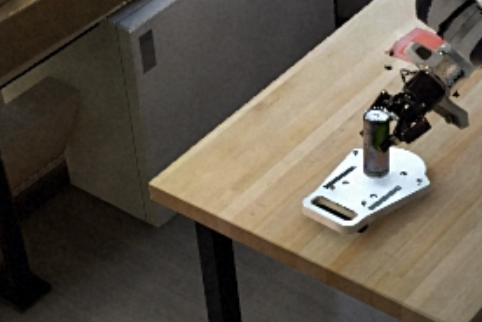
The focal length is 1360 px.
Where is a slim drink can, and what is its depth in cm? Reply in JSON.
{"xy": [371, 130], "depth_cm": 262.3}
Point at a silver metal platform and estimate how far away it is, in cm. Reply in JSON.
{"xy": [355, 205], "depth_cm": 262.8}
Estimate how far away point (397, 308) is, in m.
2.47
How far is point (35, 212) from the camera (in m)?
3.92
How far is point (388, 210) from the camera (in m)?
2.63
